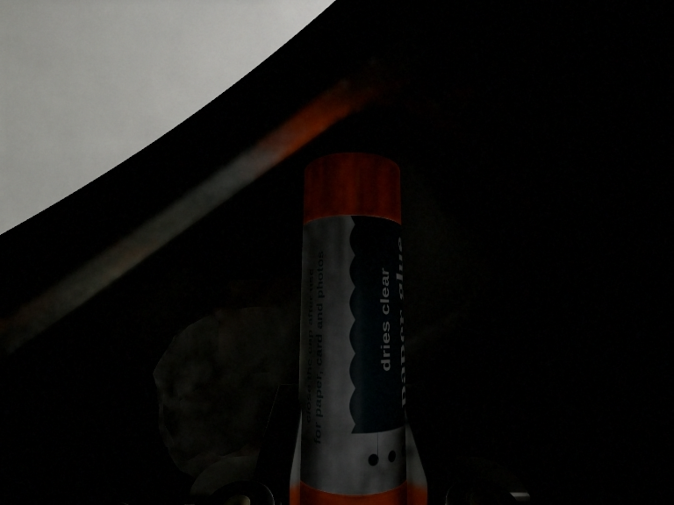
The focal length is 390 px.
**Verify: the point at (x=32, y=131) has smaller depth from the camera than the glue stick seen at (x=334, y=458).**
no

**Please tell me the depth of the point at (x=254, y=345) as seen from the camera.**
roughly 11.0 centimeters

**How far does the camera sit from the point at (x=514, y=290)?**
roughly 15.2 centimeters

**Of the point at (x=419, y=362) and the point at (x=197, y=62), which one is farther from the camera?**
the point at (x=419, y=362)

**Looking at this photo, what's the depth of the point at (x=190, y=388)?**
roughly 10.5 centimeters

